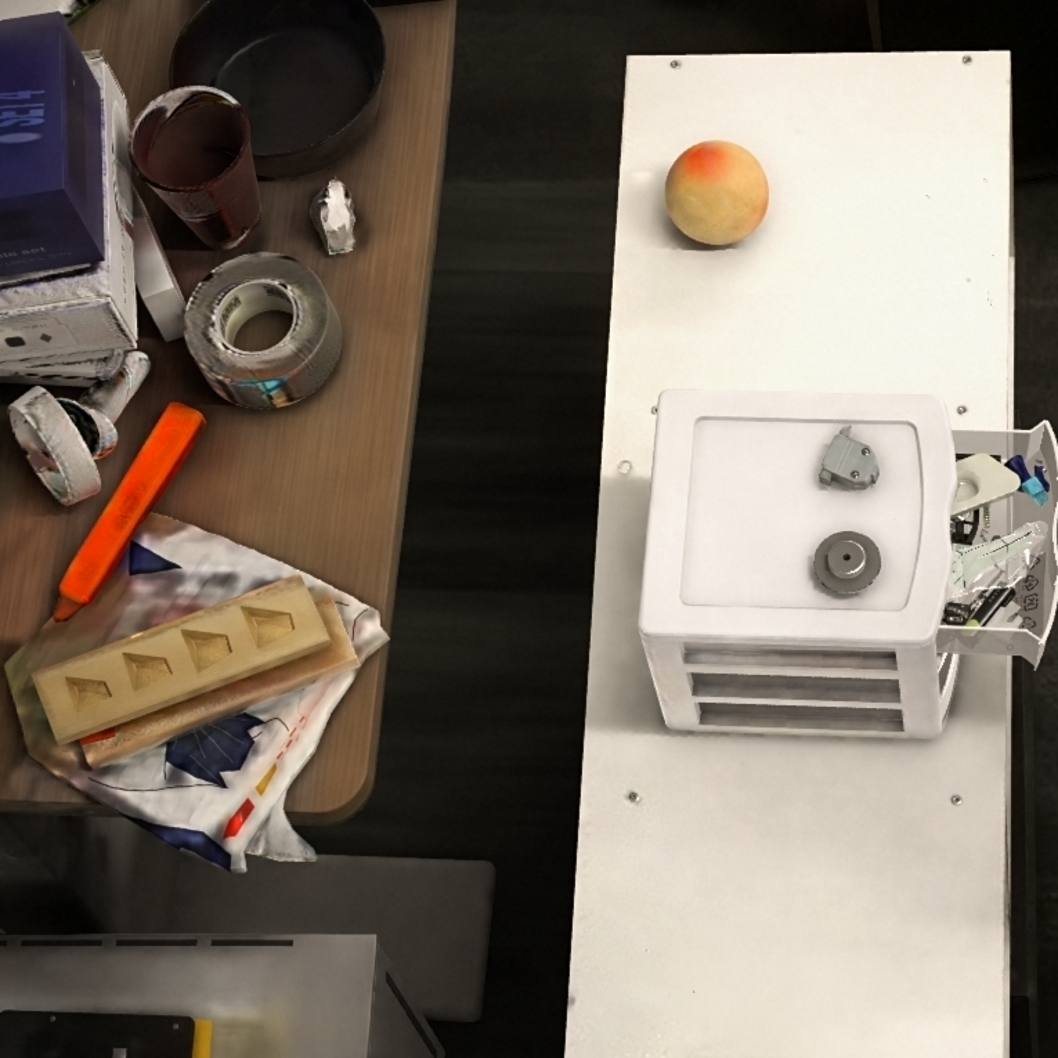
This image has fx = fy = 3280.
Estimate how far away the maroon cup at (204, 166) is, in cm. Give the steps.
Physical size ≈ 9.0 cm
Edge pixels: (167, 204), (248, 123)
Apparent size = √((248 − 167)² + (204 − 123)²) = 115 px
Distance = focal length × physical size ÷ apparent size = 3280 × 9.0 ÷ 115 = 256.7 cm
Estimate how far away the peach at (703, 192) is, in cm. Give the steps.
Physical size ≈ 7.8 cm
Edge pixels: (663, 192), (768, 192)
Apparent size = 768 − 663 = 105 px
Distance = focal length × physical size ÷ apparent size = 3280 × 7.8 ÷ 105 = 243.7 cm
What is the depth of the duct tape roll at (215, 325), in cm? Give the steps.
Physical size ≈ 12.1 cm
Edge pixels: (227, 261), (297, 401)
Apparent size = √((297 − 227)² + (401 − 261)²) = 157 px
Distance = focal length × physical size ÷ apparent size = 3280 × 12.1 ÷ 157 = 252.8 cm
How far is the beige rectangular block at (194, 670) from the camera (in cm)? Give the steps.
Physical size ≈ 22.3 cm
Edge pixels: (51, 726), (339, 615)
Apparent size = √((339 − 51)² + (726 − 615)²) = 309 px
Distance = focal length × physical size ÷ apparent size = 3280 × 22.3 ÷ 309 = 236.7 cm
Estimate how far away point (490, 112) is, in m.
3.46
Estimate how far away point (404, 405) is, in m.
2.51
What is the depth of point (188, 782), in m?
2.39
